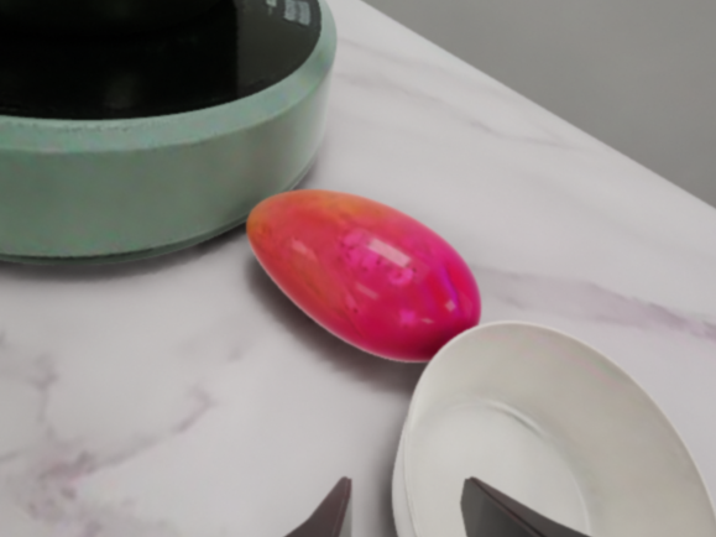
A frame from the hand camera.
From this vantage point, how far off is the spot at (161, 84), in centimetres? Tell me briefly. Maybe 18.2 centimetres.
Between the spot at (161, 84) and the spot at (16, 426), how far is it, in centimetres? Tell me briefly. Roughly 13.6 centimetres in a straight line.
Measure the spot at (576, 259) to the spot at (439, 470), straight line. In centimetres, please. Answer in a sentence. That's roughly 18.6 centimetres.
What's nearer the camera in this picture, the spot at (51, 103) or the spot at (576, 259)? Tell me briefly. The spot at (51, 103).
